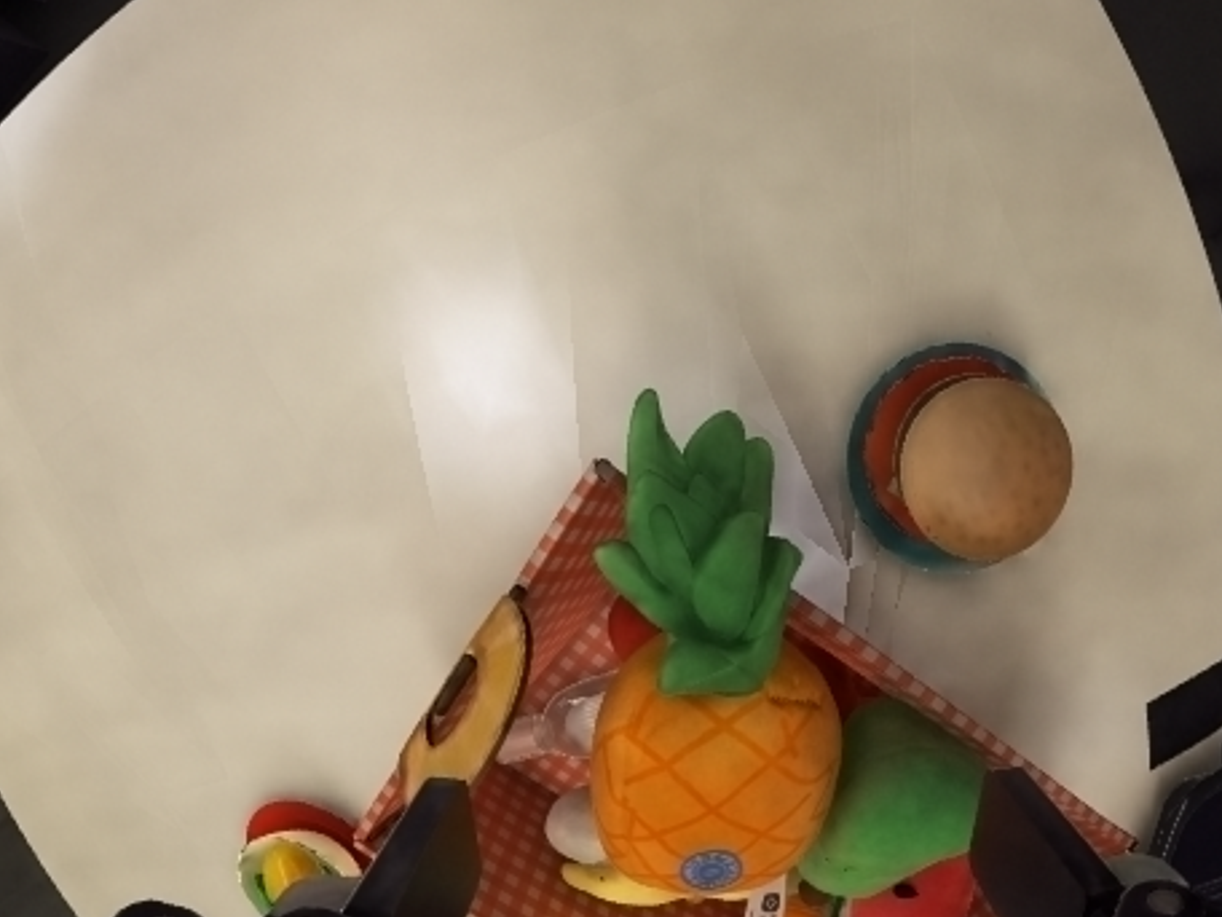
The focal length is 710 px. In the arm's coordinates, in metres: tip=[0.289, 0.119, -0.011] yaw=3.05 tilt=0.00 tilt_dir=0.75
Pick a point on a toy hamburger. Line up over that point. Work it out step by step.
Toy hamburger: pixel (1000, 446)
Spot straight below the gripper: (714, 666)
Error right in the image ≈ 0.102 m
Error up in the image ≈ 0.052 m
Image right, in the arm's axes = (cos(yaw), sin(yaw)) = (cos(3.05), sin(3.05)) = (-0.996, 0.091)
Image up, in the arm's axes = (-sin(yaw), cos(yaw)) = (-0.091, -0.996)
Move = error right × image right + error up × image up = 0.102 × (-0.996, 0.091) + 0.052 × (-0.091, -0.996) = (-0.106, -0.043) m
Goal = tip + move = (0.289, 0.119) + (-0.106, -0.043) = (0.183, 0.076) m
Distance to move = √((-0.106)² + (-0.043)²) = 0.114 m
Already lined up (within 0.02 m)? 0.114 ≥ 0.02, so no
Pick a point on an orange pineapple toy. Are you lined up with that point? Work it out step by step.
Orange pineapple toy: pixel (708, 744)
Spot straight below the gripper: (714, 666)
Error right in the image ≈ -0.002 m
Error up in the image ≈ -0.027 m
Image right, in the arm's axes = (cos(yaw), sin(yaw)) = (cos(3.05), sin(3.05)) = (-0.996, 0.091)
Image up, in the arm's axes = (-sin(yaw), cos(yaw)) = (-0.091, -0.996)
Move = error right × image right + error up × image up = -0.002 × (-0.996, 0.091) + (-0.027) × (-0.091, -0.996) = (0.004, 0.027) m
Goal = tip + move = (0.289, 0.119) + (0.004, 0.027) = (0.293, 0.146) m
Distance to move = √(0.004² + 0.027²) = 0.027 m
Lined up (within 0.02 m)? 0.027 ≥ 0.02, so no
